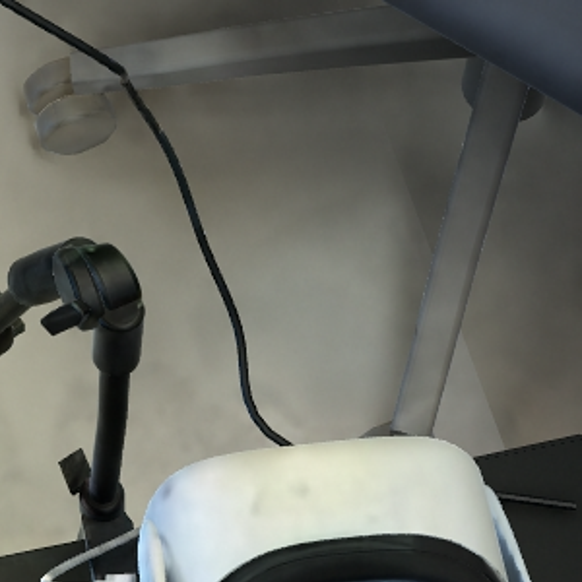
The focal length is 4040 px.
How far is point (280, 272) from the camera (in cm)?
299.3
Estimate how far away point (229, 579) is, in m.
1.878
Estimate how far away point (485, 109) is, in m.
2.884
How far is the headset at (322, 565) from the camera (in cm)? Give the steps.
True span ≈ 18.4 cm
Opposite edges: (140, 575), (521, 556)
Apparent span = √((521 − 140)² + (575 − 556)²) = 381 px
Depth = focal length × true span / apparent span = 4040 × 18.4 / 381 = 195.1 cm
